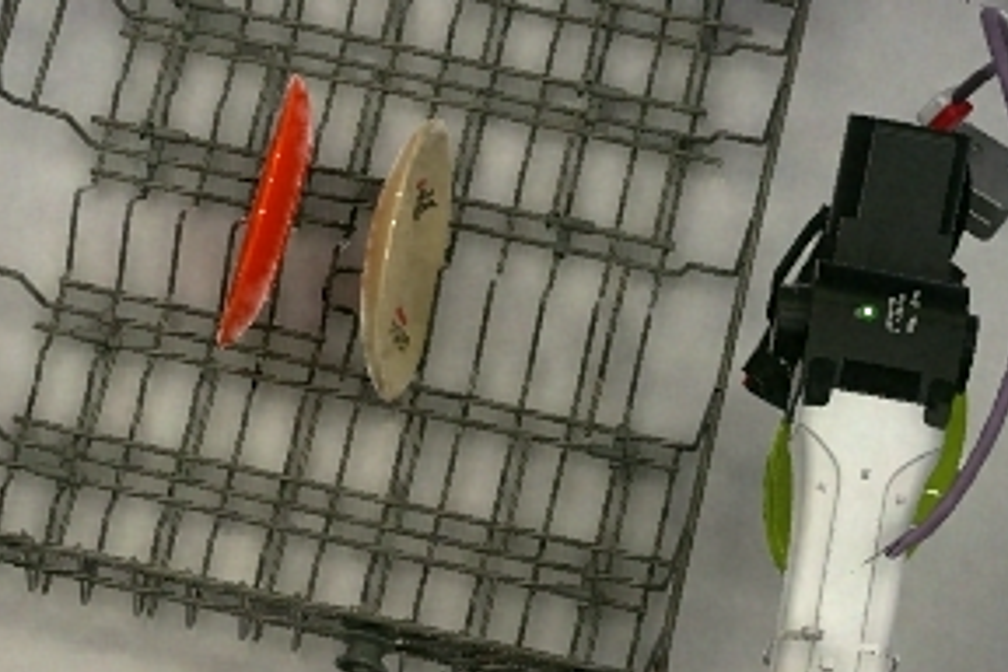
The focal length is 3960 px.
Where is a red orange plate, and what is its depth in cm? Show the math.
Location: (253, 292)
Edge pixels: (236, 338), (307, 91)
Span in pixels = √((307 − 236)² + (338 − 91)²) = 257 px
Physical span ≈ 13.6 cm
Distance = focal length × physical span ÷ span in pixels = 3960 × 13.6 ÷ 257 = 209.6 cm
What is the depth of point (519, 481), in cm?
215.5
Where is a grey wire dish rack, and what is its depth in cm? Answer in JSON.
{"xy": [369, 638], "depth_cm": 203.6}
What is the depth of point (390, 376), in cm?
215.1
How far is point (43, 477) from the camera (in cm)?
214.5
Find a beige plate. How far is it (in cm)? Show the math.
Location: (411, 239)
Edge pixels: (378, 388), (431, 119)
Span in pixels = √((431 − 378)² + (388 − 119)²) = 274 px
Physical span ≈ 14.5 cm
Distance = focal length × physical span ÷ span in pixels = 3960 × 14.5 ÷ 274 = 209.6 cm
